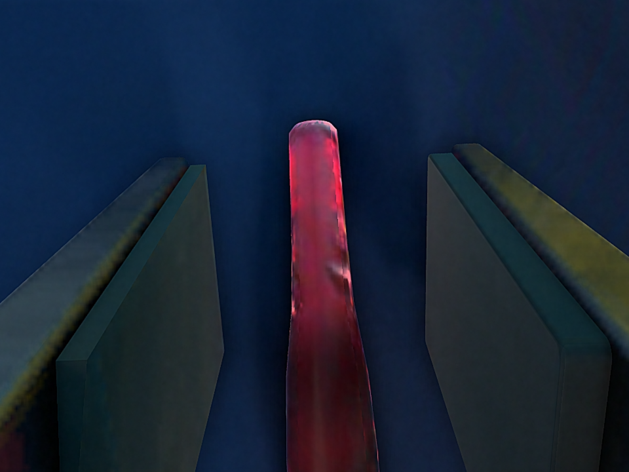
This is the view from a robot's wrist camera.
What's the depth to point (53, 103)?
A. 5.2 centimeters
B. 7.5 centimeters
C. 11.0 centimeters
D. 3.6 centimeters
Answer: C.
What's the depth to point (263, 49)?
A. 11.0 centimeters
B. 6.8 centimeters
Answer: A.
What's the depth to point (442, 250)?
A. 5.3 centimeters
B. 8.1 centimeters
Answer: B.
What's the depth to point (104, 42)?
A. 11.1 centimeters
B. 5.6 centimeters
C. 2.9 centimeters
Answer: A.
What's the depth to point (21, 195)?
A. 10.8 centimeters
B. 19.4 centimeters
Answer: A.
